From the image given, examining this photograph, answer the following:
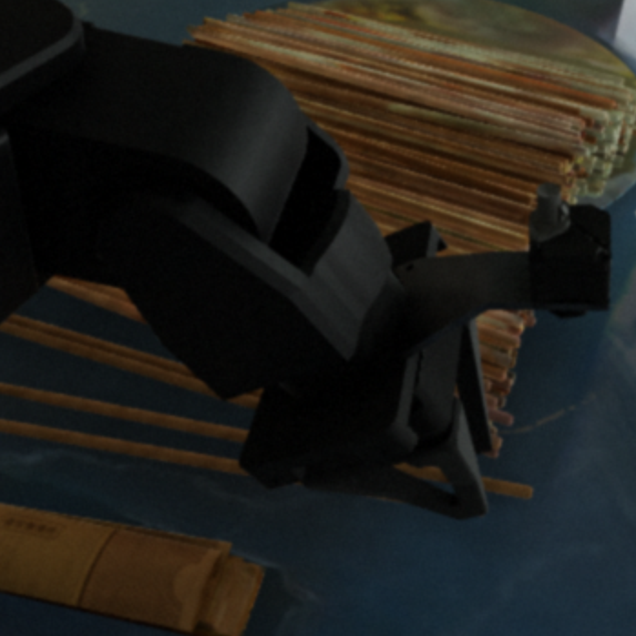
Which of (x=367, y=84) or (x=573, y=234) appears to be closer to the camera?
(x=573, y=234)

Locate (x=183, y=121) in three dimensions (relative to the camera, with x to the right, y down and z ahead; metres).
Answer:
(-0.038, -0.056, 0.232)

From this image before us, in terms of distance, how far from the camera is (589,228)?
0.791ft

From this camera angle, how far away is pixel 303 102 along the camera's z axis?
482mm

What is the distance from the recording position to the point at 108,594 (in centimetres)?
33.8

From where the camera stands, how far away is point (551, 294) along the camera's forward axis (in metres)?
0.249

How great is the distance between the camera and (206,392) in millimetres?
423

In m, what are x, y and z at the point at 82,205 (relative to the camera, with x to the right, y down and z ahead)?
(-0.067, -0.033, 0.241)

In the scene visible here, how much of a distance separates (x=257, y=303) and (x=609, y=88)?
0.397m

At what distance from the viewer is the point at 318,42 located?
0.539m

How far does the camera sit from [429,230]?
312 millimetres

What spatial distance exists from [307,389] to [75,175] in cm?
10.3

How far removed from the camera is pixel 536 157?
0.448m

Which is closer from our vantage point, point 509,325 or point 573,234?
point 573,234

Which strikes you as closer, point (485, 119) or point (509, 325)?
point (509, 325)

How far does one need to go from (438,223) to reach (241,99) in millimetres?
196

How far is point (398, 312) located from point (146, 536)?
0.153 m
